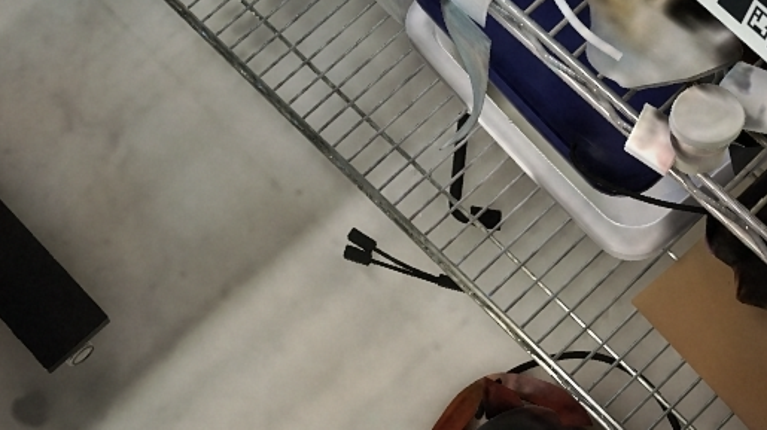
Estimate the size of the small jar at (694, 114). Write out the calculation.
Real size ≈ 6.1 cm
Opposite edges: (659, 172), (713, 84)
Apparent size = √((713 - 659)² + (172 - 84)²) = 103 px
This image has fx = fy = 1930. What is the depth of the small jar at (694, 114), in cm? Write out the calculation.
Depth = focal length × real size / apparent size = 1930 × 6.1 / 103 = 114.3 cm
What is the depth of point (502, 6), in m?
1.165
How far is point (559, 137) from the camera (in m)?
1.546
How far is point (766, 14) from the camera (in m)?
1.079
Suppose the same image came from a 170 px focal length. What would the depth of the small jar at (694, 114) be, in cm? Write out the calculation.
Depth = focal length × real size / apparent size = 170 × 6.1 / 103 = 10.1 cm
